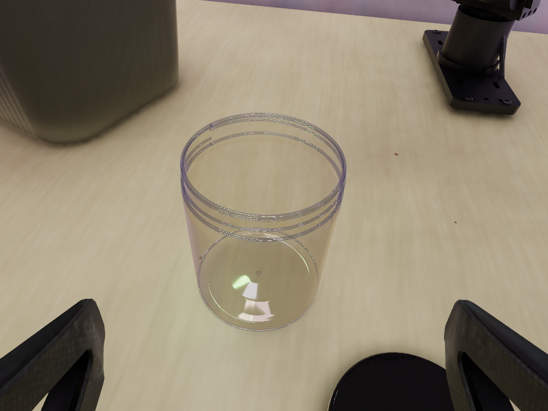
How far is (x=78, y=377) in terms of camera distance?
0.293 ft

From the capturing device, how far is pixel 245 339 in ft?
0.714

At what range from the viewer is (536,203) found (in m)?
0.314

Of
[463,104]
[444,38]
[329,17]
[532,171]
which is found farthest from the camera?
[329,17]

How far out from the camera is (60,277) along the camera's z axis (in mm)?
239

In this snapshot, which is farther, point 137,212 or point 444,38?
point 444,38

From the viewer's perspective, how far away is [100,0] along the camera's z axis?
28.5 centimetres

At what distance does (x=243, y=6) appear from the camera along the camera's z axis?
61.0 centimetres

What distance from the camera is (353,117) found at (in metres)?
0.390

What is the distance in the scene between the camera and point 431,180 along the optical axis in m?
0.327

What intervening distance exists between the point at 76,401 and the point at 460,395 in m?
0.092

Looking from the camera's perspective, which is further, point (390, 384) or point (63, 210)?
point (63, 210)

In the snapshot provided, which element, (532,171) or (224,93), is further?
(224,93)

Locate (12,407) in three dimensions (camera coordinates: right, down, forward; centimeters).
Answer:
(-4.6, 3.5, 6.5)

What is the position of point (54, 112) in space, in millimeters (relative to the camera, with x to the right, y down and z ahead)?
(-183, -78, 306)

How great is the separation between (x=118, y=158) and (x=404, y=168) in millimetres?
254

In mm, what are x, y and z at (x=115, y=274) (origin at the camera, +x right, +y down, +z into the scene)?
(-104, 45, 243)

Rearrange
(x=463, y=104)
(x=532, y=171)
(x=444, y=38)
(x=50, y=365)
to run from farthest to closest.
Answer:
1. (x=444, y=38)
2. (x=463, y=104)
3. (x=532, y=171)
4. (x=50, y=365)

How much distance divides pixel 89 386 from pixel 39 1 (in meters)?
0.266

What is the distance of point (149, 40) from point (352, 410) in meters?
0.340

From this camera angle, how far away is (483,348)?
0.277ft

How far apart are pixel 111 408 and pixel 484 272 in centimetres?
24.5

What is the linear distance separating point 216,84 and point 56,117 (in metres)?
0.177
